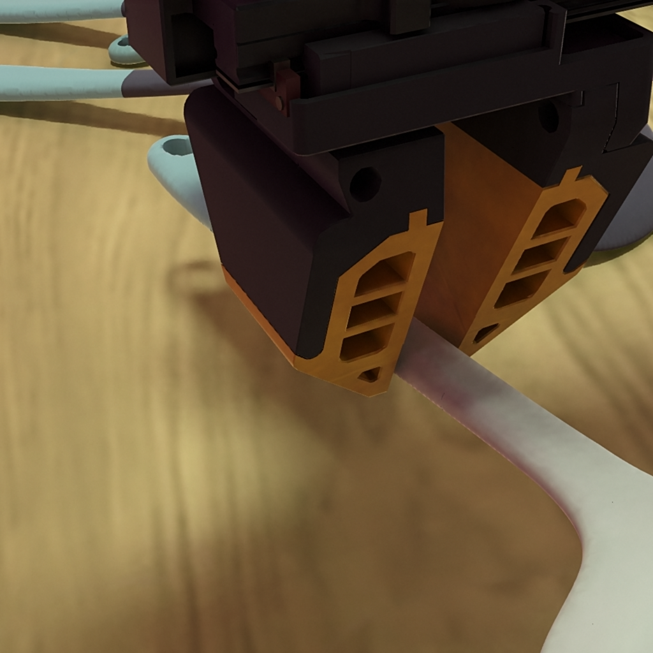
What distance separates the point at <574, 120> from the camera?

188 millimetres

what is distance of the point at <590, 603> to the camera

163 millimetres

What's the z-distance of the point at <381, 60> from the camera?

166 millimetres

Estimate the camera's range to the point at <175, 46>.

177 millimetres

